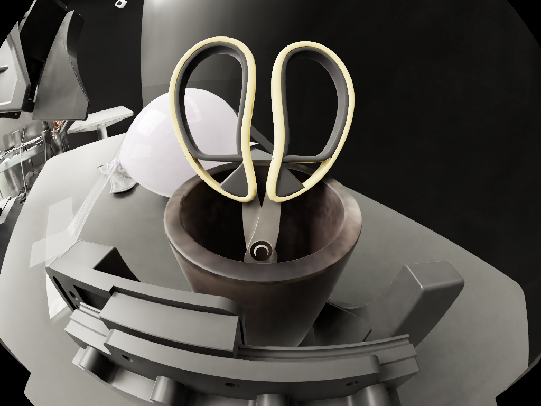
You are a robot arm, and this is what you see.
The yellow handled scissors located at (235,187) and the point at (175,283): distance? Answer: Around 15.0 centimeters.
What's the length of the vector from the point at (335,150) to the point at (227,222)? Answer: Around 7.2 centimeters.
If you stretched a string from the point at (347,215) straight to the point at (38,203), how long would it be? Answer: Around 55.4 centimeters.
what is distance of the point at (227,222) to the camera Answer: Around 12.4 centimeters.
